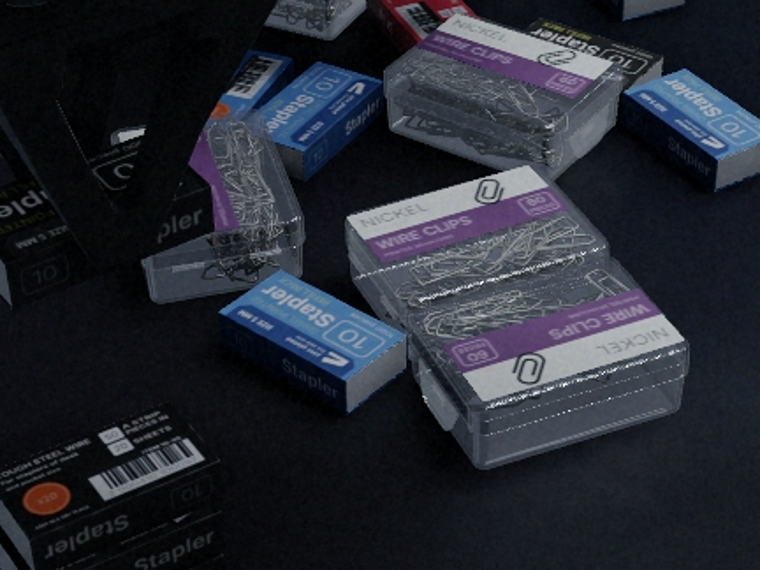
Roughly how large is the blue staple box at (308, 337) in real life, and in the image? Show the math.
Physical size ~ 5.3 cm
Endpoints: (238, 299), (388, 381)
Size in pixels = sqrt((388 - 238)**2 + (381 - 299)**2) = 171 px
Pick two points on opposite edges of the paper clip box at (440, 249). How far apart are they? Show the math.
Physical size ~ 7.1 cm
Endpoints: (355, 283), (569, 199)
Size in pixels = sqrt((569 - 355)**2 + (283 - 199)**2) = 230 px
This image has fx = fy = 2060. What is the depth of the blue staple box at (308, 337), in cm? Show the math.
Depth = focal length * physical size / size in pixels = 2060 * 5.3 / 171 = 63.8 cm
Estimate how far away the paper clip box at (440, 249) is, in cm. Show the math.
Depth = focal length * physical size / size in pixels = 2060 * 7.1 / 230 = 63.6 cm
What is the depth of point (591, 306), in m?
0.589
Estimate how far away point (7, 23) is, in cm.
37.8
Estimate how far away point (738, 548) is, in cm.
54.7
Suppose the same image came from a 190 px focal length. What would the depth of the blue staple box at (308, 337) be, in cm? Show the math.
Depth = focal length * physical size / size in pixels = 190 * 5.3 / 171 = 5.9 cm
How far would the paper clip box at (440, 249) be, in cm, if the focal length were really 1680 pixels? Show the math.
Depth = focal length * physical size / size in pixels = 1680 * 7.1 / 230 = 51.9 cm
